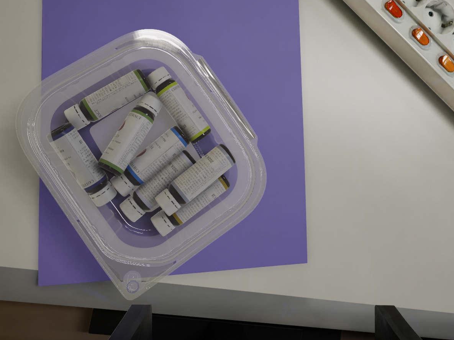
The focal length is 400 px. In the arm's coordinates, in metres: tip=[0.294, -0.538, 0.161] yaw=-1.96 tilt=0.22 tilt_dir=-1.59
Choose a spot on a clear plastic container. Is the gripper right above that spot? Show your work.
Clear plastic container: pixel (179, 150)
Going straight down, the gripper lands at: (210, 229)
Offset right in the image ≈ -0.027 m
Offset up in the image ≈ 0.067 m
Image right, in the arm's axes = (cos(yaw), sin(yaw)) = (cos(-1.96), sin(-1.96)) = (-0.379, -0.925)
Image up, in the arm's axes = (-sin(yaw), cos(yaw)) = (0.925, -0.379)
Move = offset right * image right + offset up * image up = -0.027 * (-0.379, -0.925) + 0.067 * (0.925, -0.379) = (0.072, 0.000) m
Target = tip + move = (0.294, -0.538) + (0.072, 0.000) = (0.366, -0.538) m
Length of the move = sqrt(0.072^2 + 0.000^2) = 0.072 m
Lined up (within 0.02 m)? 0.072 >= 0.02, so no
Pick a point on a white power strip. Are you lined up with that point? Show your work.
White power strip: pixel (425, 14)
Going straight down, the gripper lands at: (210, 229)
Offset right in the image ≈ 0.244 m
Offset up in the image ≈ 0.219 m
Image right, in the arm's axes = (cos(yaw), sin(yaw)) = (cos(-1.96), sin(-1.96)) = (-0.379, -0.925)
Image up, in the arm's axes = (-sin(yaw), cos(yaw)) = (0.925, -0.379)
Move = offset right * image right + offset up * image up = 0.244 * (-0.379, -0.925) + 0.219 * (0.925, -0.379) = (0.110, -0.309) m
Target = tip + move = (0.294, -0.538) + (0.110, -0.309) = (0.404, -0.847) m
Length of the move = sqrt(0.110^2 + (-0.309)^2) = 0.328 m
Lined up (within 0.02 m)? 0.328 >= 0.02, so no
